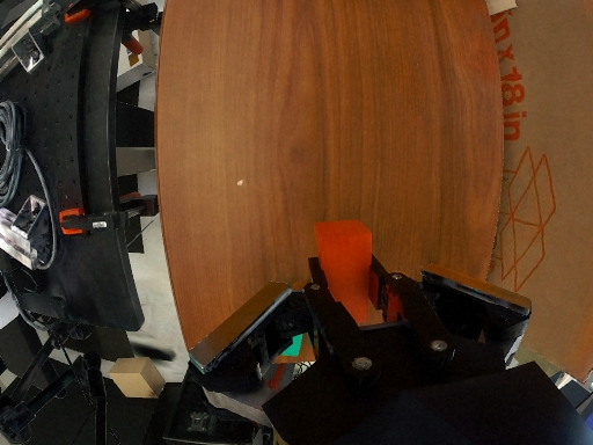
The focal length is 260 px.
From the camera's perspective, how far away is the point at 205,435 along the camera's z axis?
0.746 meters

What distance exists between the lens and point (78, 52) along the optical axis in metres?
0.188

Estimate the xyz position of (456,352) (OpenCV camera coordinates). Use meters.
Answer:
(0.053, 0.043, 0.069)

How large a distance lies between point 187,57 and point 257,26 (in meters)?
0.064

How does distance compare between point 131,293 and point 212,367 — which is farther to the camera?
point 131,293

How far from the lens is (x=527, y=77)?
172mm

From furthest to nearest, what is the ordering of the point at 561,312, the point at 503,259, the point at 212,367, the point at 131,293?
the point at 131,293
the point at 503,259
the point at 561,312
the point at 212,367

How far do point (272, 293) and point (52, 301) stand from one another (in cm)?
39.1

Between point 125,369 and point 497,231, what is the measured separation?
154.8 centimetres

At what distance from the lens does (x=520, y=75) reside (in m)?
0.180

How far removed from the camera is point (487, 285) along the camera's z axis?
3.69 inches

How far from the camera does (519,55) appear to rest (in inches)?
6.78

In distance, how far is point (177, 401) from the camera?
88.9 centimetres

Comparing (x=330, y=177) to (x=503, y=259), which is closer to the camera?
(x=330, y=177)

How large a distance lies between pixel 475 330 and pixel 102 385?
39.8cm

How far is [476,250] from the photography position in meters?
0.237

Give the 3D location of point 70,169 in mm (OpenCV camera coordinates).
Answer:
(-259, -60, 221)
